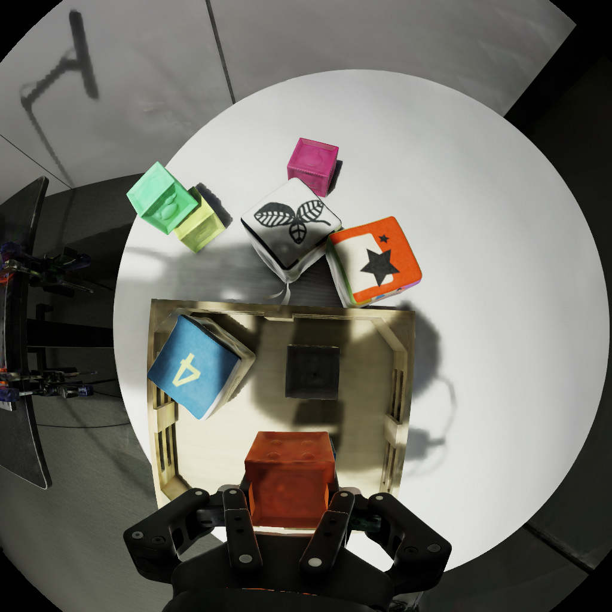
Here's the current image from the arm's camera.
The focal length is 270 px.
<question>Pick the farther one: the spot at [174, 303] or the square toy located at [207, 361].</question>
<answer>the spot at [174, 303]</answer>
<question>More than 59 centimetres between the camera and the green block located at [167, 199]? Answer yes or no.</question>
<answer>no</answer>
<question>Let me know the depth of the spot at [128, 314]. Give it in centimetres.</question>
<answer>approximately 32.8 centimetres</answer>
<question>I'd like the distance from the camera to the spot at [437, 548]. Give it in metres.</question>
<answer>approximately 0.067 metres</answer>
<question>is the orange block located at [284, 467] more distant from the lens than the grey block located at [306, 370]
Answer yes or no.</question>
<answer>no</answer>
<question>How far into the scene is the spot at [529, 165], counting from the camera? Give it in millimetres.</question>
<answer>approximately 377 millimetres</answer>
